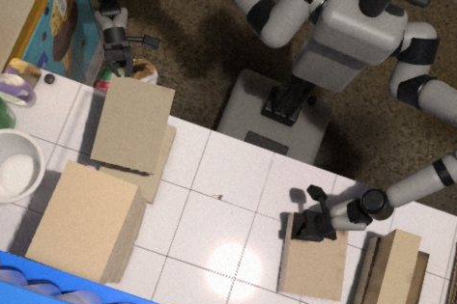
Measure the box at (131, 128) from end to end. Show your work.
True size ≈ 22.2 cm
Edge pixels: (122, 166), (143, 81)
Size in the image = √((143 - 122)² + (166 - 81)²) = 88 px
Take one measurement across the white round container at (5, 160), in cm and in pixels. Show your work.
True size ≈ 19.3 cm
Edge pixels: (5, 128), (5, 203)
Size in the image = 203 - 128 = 75 px
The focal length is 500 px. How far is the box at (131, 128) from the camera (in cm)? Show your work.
Depth = focal length · true size / size in the image = 500 · 22.2 / 88 = 126.1 cm
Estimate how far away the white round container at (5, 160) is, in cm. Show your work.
Depth = focal length · true size / size in the image = 500 · 19.3 / 75 = 128.7 cm
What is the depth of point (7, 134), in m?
1.28
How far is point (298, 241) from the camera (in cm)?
137.8
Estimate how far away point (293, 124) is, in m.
2.23
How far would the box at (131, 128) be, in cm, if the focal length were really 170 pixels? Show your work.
Depth = focal length · true size / size in the image = 170 · 22.2 / 88 = 42.9 cm
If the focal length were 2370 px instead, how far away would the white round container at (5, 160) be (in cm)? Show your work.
Depth = focal length · true size / size in the image = 2370 · 19.3 / 75 = 609.9 cm
